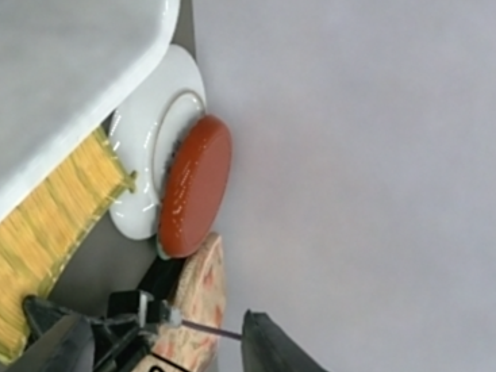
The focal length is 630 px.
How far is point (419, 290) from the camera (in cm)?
78.8
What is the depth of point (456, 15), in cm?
58.2
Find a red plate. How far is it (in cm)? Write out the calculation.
Location: (184, 202)
Edges: (174, 256), (217, 117)
Apparent size = sqrt((217 - 174)^2 + (256 - 117)^2) = 145 px
Real size: about 16.3 cm
Depth = focal length * real size / apparent size = 630 * 16.3 / 145 = 70.8 cm
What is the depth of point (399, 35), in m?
0.617
